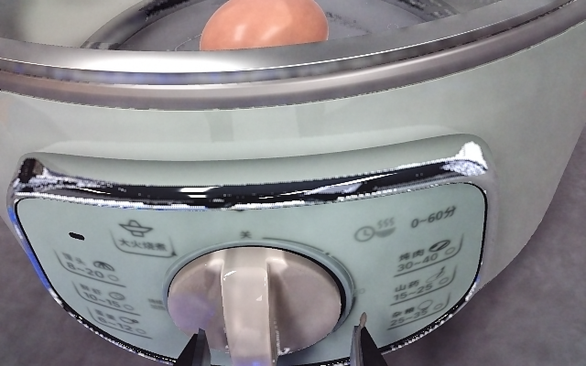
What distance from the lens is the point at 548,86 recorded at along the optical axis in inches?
4.15

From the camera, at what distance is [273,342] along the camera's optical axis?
0.10 metres

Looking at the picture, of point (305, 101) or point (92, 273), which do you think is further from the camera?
point (92, 273)

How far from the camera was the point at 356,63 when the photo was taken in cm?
8.3

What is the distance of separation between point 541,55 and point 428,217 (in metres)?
0.04

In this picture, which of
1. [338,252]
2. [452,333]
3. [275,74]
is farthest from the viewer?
[452,333]

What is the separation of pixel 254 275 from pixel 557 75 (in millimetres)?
77

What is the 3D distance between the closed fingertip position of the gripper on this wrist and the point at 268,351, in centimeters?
0.9

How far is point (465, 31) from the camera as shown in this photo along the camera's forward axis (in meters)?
0.09

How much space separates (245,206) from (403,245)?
0.04 meters

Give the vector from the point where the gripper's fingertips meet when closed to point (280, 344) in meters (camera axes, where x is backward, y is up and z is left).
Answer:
(-0.002, -0.002, 0.000)

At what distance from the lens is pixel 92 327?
0.444ft

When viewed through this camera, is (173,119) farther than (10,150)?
No

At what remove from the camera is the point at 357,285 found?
0.367ft

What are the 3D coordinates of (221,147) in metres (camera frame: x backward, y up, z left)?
(-0.092, 0.007, 0.013)

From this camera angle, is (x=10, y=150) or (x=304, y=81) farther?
(x=10, y=150)

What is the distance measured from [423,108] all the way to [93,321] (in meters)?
0.10

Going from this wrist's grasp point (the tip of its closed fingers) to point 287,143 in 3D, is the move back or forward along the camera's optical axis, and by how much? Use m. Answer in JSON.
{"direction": "back", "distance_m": 0.017}

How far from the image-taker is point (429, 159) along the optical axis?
94 mm

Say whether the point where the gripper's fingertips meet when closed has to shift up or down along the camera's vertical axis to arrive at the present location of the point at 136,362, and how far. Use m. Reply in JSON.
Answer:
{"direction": "down", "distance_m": 0.036}

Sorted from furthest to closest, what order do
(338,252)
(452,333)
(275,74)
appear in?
(452,333) > (338,252) > (275,74)

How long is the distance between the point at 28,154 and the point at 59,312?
128 millimetres

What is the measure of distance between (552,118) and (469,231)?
0.03 meters

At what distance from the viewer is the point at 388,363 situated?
0.19 m

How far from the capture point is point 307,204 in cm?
9.1

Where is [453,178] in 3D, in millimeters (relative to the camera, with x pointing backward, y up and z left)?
(-96, 1, -31)

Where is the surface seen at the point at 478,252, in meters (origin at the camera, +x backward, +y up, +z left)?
(-0.120, -0.017, -0.045)
